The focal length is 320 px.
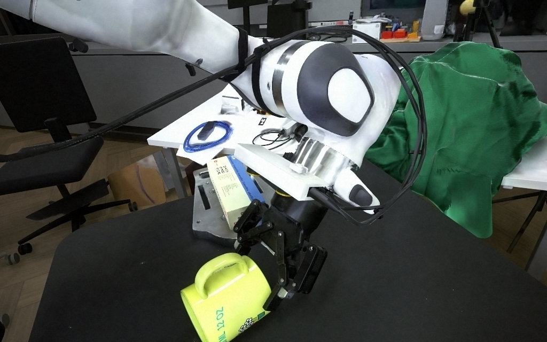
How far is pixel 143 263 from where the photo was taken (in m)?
0.551

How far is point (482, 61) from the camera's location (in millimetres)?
750

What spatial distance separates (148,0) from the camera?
218mm

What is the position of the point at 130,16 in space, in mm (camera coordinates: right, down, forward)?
(-98, -106, 217)

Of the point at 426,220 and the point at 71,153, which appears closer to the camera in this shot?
the point at 426,220

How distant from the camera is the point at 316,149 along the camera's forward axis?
39.4cm

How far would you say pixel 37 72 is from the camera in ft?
5.269

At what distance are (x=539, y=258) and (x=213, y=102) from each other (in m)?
1.198

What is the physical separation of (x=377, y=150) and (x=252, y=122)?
19.52 inches

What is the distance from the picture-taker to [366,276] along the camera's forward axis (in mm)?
484

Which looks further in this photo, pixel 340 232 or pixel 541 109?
pixel 541 109

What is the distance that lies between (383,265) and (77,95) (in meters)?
1.806

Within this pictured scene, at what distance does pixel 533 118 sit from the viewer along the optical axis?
725mm

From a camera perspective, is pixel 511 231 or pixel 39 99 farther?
pixel 39 99

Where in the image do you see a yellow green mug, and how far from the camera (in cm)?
(234, 306), 38.0 cm

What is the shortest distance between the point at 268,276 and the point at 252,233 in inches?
3.96

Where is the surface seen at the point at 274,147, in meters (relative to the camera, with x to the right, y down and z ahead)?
(0.002, -0.066, 0.897)

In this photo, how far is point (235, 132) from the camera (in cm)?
104.8
